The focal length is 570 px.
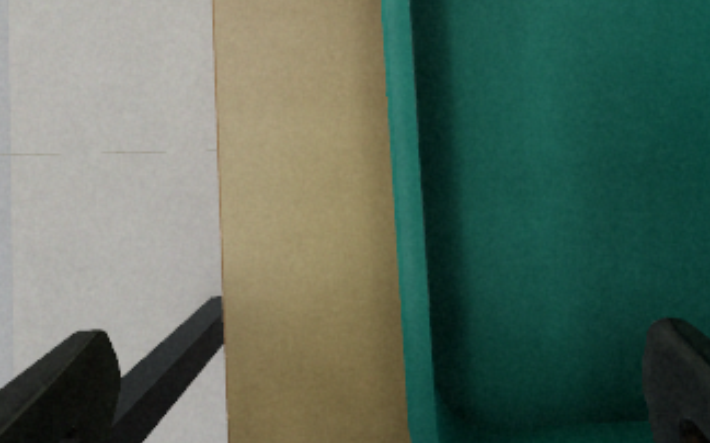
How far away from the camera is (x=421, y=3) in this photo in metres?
0.116

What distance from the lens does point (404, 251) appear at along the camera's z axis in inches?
4.04

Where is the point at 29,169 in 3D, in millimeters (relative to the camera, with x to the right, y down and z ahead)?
(-504, -88, 910)

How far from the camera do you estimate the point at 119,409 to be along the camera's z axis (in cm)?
55.8

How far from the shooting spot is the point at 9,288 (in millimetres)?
945

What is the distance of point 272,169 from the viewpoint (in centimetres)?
12.9

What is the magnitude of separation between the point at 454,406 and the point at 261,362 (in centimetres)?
4.4

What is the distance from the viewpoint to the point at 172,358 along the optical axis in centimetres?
66.8

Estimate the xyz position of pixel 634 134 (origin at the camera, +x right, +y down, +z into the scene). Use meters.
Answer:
(0.060, -0.019, 0.117)

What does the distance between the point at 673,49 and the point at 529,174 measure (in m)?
0.041

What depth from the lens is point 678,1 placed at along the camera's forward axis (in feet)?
0.366

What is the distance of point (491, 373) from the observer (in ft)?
0.421

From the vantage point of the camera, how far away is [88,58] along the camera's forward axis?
87.3 centimetres

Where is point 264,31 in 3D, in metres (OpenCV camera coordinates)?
(-0.020, -0.043, 0.124)

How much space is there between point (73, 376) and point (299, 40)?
77mm
